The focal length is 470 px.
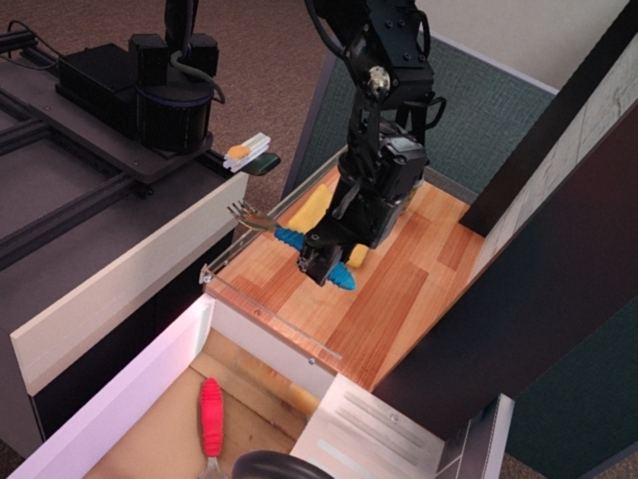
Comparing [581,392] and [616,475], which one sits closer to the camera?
[581,392]

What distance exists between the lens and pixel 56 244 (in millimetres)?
524

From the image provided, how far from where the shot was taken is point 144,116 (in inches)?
21.98

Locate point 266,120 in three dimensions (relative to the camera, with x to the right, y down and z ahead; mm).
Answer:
(-196, -440, 1742)

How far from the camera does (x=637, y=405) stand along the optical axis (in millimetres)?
849

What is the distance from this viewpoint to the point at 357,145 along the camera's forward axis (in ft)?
0.987

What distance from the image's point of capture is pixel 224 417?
1.635 ft

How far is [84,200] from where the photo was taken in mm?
527

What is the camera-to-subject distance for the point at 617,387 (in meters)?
0.848

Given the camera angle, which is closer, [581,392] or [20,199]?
[20,199]

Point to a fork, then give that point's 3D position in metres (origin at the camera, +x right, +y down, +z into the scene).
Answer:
(293, 237), at (-0.022, -0.002, 0.404)

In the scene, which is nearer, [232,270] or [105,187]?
[232,270]

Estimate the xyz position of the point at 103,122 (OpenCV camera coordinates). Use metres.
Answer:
(-0.276, -0.150, 0.601)

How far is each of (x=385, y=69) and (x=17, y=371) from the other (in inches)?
18.84

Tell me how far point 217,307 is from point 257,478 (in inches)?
10.18

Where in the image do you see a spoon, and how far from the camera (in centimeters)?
[213, 390], 50.2 centimeters

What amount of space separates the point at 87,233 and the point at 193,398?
22.7 cm

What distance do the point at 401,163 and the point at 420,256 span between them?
343mm

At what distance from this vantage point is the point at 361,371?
466 mm
